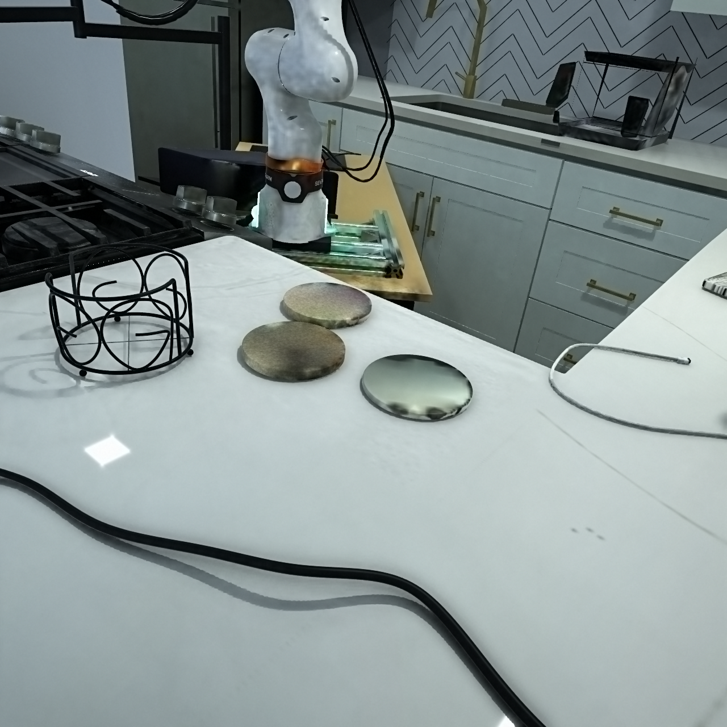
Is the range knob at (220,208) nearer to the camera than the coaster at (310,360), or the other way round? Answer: the coaster
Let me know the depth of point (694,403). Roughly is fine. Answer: 58 cm
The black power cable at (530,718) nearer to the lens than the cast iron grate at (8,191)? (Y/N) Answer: Y
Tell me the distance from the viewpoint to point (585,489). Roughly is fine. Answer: 46 cm
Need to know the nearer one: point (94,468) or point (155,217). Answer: point (94,468)
